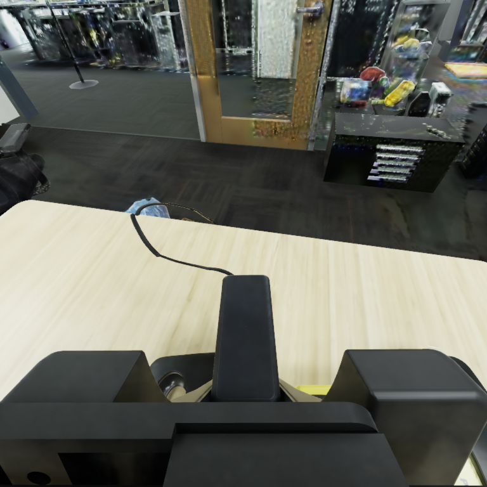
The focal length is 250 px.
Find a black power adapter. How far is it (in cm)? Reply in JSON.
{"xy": [252, 351], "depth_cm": 11.8}
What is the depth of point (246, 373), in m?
0.110
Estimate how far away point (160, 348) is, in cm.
23.8
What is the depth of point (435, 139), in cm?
146.8
